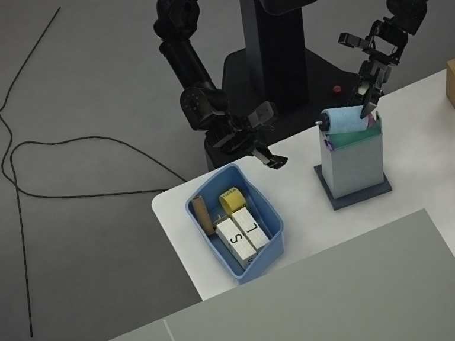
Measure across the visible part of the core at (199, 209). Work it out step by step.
True size ≈ 11.4 cm
Opposite edges: (195, 196), (209, 234)
Size in pixels = √((209 - 195)² + (234 - 196)²) = 40 px
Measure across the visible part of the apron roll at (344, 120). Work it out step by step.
True size ≈ 6.8 cm
Opposite edges: (343, 107), (346, 132)
Size in pixels = √((346 - 343)² + (132 - 107)²) = 25 px
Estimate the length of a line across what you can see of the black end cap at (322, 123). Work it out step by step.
True size ≈ 5.1 cm
Opposite edges: (322, 113), (322, 132)
Size in pixels = 132 - 113 = 19 px
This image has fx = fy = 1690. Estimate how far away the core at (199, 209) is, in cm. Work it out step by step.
Depth = focal length × true size / size in pixels = 1690 × 11.4 / 40 = 481.6 cm
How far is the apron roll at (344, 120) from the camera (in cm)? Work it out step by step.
Depth = focal length × true size / size in pixels = 1690 × 6.8 / 25 = 459.7 cm
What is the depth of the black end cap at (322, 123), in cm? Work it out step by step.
Depth = focal length × true size / size in pixels = 1690 × 5.1 / 19 = 453.6 cm
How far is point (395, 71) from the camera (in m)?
6.01
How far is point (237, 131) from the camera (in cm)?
435.6
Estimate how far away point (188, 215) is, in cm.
478.2
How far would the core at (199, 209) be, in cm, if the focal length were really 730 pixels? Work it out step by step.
Depth = focal length × true size / size in pixels = 730 × 11.4 / 40 = 208.1 cm
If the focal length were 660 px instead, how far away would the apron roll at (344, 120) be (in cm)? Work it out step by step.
Depth = focal length × true size / size in pixels = 660 × 6.8 / 25 = 179.5 cm
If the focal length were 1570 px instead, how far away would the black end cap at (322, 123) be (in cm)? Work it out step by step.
Depth = focal length × true size / size in pixels = 1570 × 5.1 / 19 = 421.4 cm
